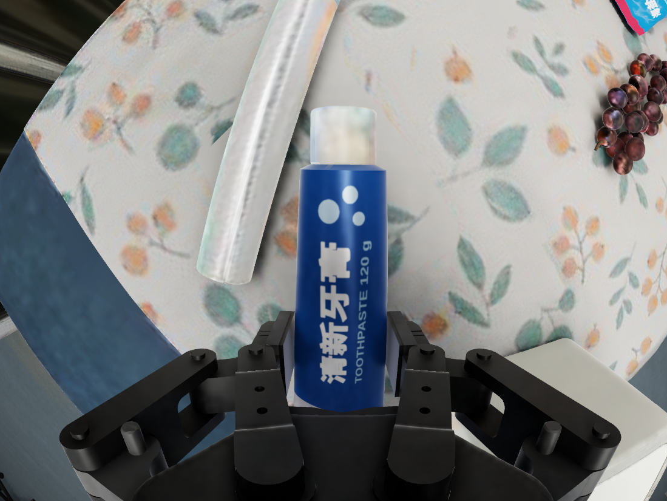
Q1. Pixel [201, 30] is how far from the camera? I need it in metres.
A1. 0.209 m

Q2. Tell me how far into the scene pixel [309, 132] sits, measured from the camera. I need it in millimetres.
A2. 226 mm

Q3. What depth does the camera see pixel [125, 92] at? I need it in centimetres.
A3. 21.8 cm

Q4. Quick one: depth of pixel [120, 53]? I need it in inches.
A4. 8.3 in

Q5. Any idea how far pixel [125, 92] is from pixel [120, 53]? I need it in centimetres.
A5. 3.8 cm

